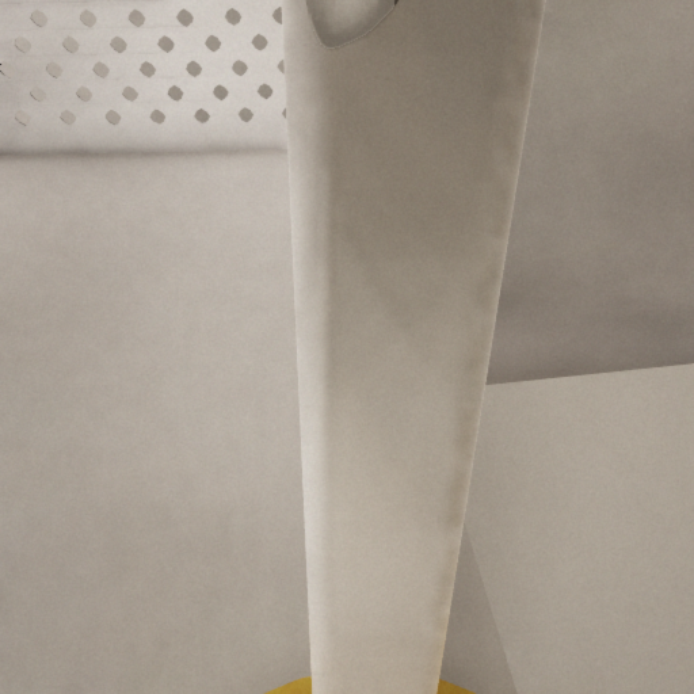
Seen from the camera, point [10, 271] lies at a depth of 0.258 meters.
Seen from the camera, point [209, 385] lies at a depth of 0.196 meters.
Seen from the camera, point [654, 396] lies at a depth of 0.529 meters.
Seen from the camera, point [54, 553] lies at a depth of 0.144 meters.
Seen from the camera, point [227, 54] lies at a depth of 0.361 meters.
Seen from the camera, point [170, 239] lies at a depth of 0.285 meters.
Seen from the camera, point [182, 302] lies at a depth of 0.238 meters.
